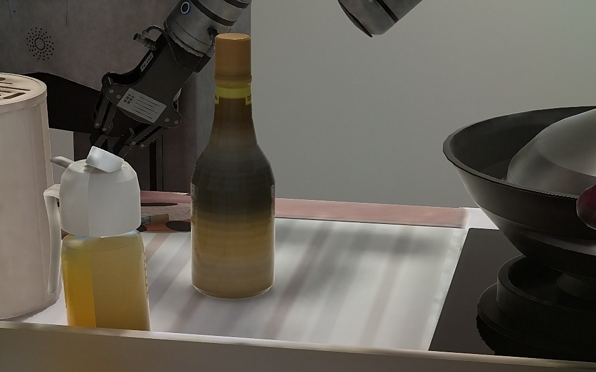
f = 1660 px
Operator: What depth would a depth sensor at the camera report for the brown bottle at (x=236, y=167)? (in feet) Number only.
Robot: 5.0
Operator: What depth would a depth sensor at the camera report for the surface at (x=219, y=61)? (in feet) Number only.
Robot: 5.0
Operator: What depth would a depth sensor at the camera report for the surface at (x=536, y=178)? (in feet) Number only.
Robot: 4.6
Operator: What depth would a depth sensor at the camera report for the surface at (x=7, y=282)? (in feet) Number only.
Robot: 4.9
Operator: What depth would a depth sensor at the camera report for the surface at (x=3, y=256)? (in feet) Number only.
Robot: 4.9
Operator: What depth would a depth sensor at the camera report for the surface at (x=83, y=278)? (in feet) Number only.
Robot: 4.4
